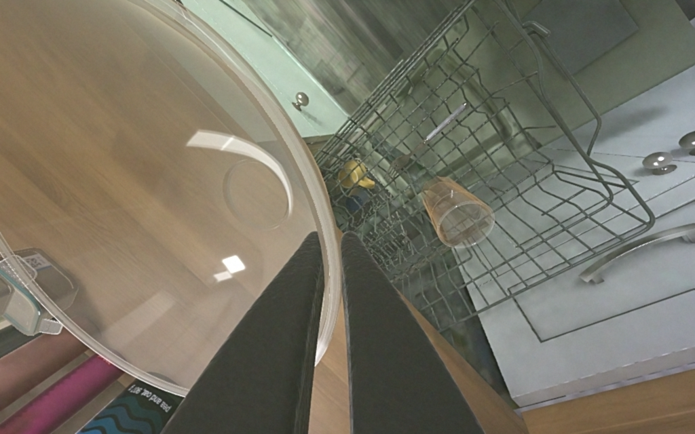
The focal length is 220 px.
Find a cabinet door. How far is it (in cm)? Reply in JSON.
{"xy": [275, 65], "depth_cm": 62.3}
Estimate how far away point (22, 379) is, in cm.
33.6
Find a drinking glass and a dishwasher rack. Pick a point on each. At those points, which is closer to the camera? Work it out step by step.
Drinking glass: pixel (455, 230), depth: about 39.4 cm
Dishwasher rack: pixel (399, 202), depth: about 48.2 cm
Compare the depths: 39.4 < 48.2
Answer: drinking glass
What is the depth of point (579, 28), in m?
0.411
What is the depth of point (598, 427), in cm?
23.9
